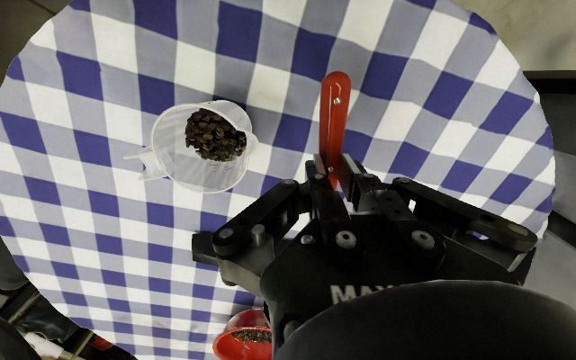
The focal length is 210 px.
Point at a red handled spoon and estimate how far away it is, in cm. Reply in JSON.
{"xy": [334, 82], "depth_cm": 13.1}
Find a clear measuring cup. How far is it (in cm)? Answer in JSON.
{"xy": [166, 155], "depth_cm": 20.0}
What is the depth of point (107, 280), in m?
0.398
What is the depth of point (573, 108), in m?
0.466
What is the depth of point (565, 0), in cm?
79.0
